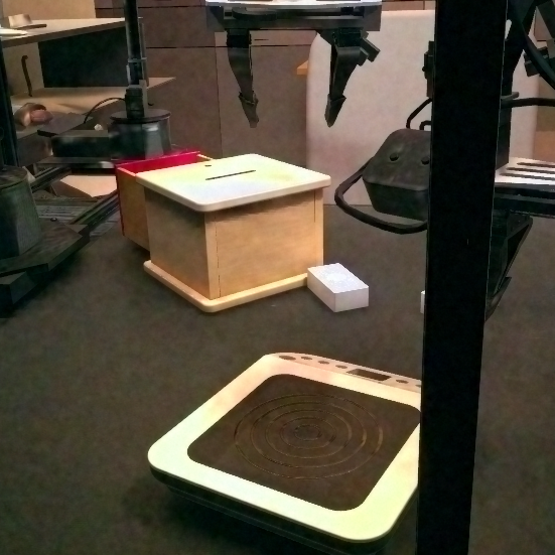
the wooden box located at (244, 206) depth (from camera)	678 millimeters.
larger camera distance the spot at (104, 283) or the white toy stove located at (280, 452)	The spot at (104, 283).
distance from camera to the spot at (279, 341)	626 millimeters.
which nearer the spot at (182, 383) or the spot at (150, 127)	The spot at (182, 383).
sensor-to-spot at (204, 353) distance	612 millimeters.
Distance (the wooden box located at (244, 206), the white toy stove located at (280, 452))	310 millimeters.
